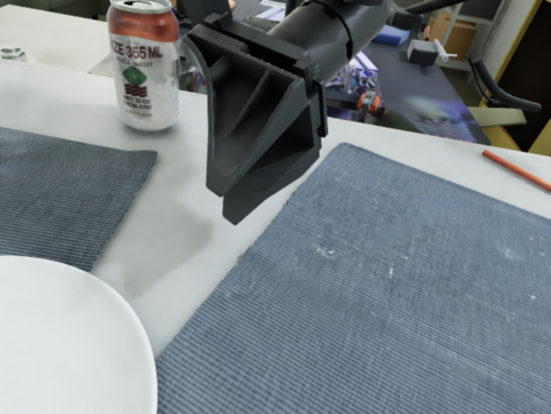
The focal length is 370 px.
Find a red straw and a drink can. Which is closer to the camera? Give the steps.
Red straw: at (542, 185), depth ≈ 43.0 cm
Drink can: at (133, 21), depth ≈ 32.7 cm
Compare the depths: 32.7 < 43.0
Answer: drink can
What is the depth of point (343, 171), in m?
0.396
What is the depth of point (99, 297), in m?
0.223
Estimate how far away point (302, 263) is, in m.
0.289
